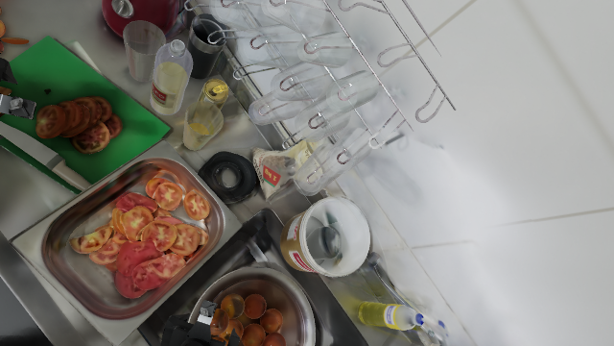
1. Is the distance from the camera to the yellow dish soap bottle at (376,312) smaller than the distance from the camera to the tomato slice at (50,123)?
no
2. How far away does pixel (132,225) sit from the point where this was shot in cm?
Seen from the camera, pixel (132,225) lies at a depth of 73.8 cm.
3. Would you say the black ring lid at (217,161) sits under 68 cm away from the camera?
no
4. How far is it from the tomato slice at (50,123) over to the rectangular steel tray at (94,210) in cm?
Going straight from the tomato slice at (50,123) to the rectangular steel tray at (94,210) covers 20.1 cm.
